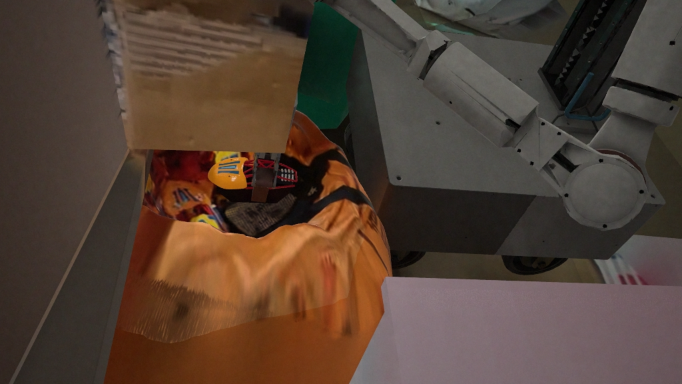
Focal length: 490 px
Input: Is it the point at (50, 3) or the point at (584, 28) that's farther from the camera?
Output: The point at (584, 28)
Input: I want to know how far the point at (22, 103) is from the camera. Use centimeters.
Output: 27.4 cm
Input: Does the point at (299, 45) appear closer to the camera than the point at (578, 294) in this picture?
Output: No
